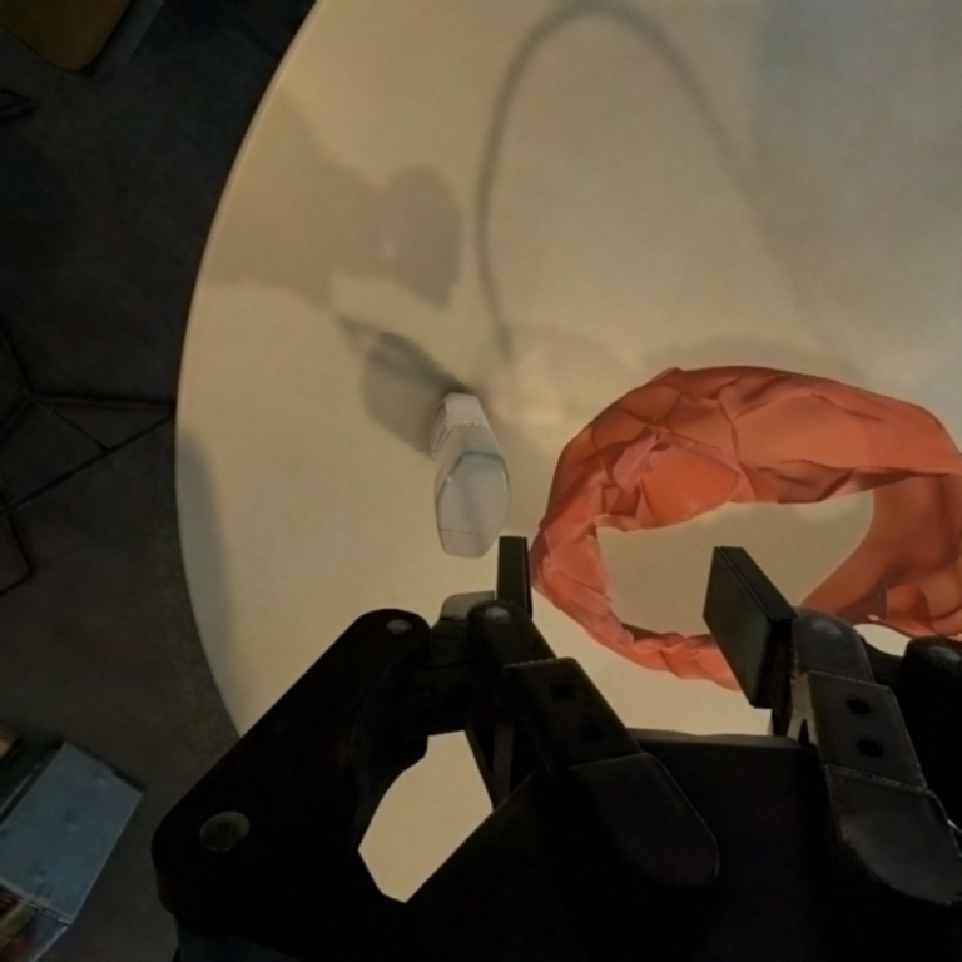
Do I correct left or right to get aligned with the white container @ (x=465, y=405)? left
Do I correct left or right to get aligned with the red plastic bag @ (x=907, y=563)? right
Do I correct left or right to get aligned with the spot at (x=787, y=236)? right
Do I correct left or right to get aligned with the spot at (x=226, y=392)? left
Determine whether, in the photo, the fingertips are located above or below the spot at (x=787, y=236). below
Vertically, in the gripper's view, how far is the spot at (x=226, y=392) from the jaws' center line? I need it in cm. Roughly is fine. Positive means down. -1
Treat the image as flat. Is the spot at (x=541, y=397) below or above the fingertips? above
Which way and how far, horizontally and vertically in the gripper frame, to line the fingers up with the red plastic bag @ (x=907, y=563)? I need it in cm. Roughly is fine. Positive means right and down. (21, 9)
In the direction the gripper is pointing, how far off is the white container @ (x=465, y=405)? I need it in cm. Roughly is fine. 17
